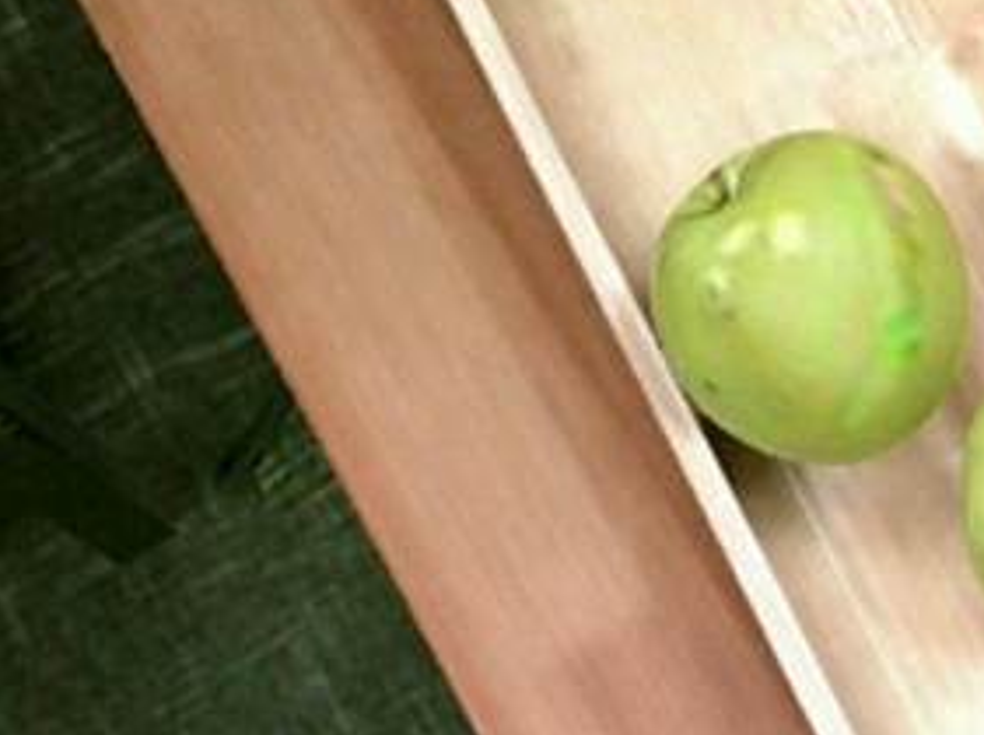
What would you say the width of the green apple at (838, 299) is? 3.3 inches
The green apple at (838, 299) — depth? 24.8 inches
